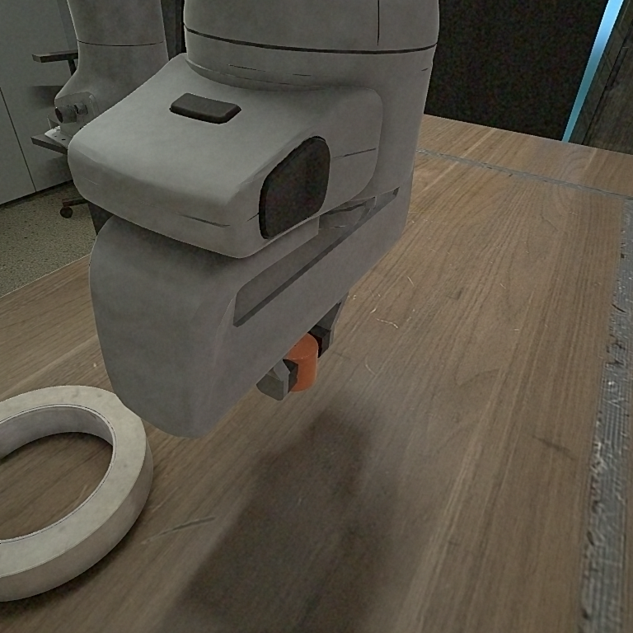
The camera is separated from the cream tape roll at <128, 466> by 24 centimetres.
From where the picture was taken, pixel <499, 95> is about 182 centimetres away.
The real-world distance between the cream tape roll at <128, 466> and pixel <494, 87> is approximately 203 centimetres.
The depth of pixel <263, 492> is 26 centimetres.
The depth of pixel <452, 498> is 26 centimetres.
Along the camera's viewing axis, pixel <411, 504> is 26 centimetres out.
